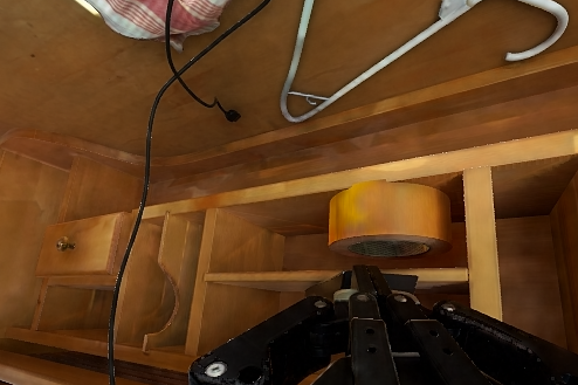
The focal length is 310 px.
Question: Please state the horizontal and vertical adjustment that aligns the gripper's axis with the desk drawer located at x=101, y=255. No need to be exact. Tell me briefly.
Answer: Move 31 centimetres to the left and 7 centimetres down.

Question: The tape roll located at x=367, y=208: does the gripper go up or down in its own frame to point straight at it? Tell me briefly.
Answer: Move the gripper up.

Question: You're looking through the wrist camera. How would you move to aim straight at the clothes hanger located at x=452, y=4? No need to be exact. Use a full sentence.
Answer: Relative to where the gripper currently aims, the clothes hanger lies 9 centimetres to the right and 19 centimetres up.

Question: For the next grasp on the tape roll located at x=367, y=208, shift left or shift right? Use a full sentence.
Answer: Relative to my fingers, the tape roll located at x=367, y=208 is on my right.

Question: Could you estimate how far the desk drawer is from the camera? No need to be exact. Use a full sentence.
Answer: Along the camera's viewing axis, the desk drawer is 40 centimetres out.

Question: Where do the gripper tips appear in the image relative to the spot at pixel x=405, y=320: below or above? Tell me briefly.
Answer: The gripper tips appear above the spot at pixel x=405, y=320 in the image.

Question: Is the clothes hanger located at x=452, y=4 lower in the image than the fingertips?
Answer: No.

